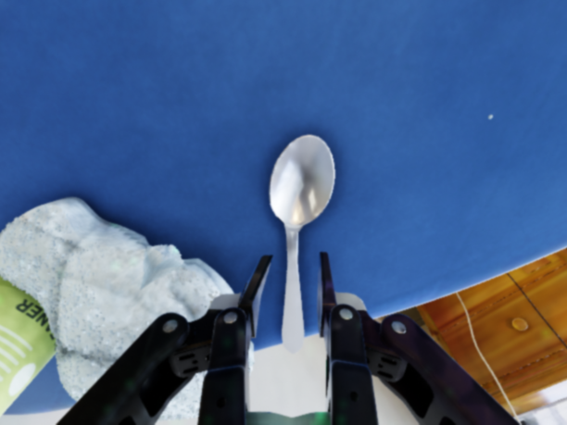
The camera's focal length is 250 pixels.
Estimate how far the metal spoon seen at (305,198) sits to the left or right of the gripper tips. Use m. Answer in JSON. Positive means left. -> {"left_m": -0.009}
Please state the horizontal and vertical adjustment that aligns the gripper's axis with the spot at pixel (44,53). Use m. Answer in JSON. Count left and down as positive. -> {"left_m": 0.115, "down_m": -0.105}
Is the spot at pixel (546,185) positioned to the left or right of the gripper in this frame? Answer in JSON. -> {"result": "right"}
How far forward is the spot at pixel (546,185), measured from the fingertips along where the gripper points (m)? Answer in JSON. -> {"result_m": 0.020}
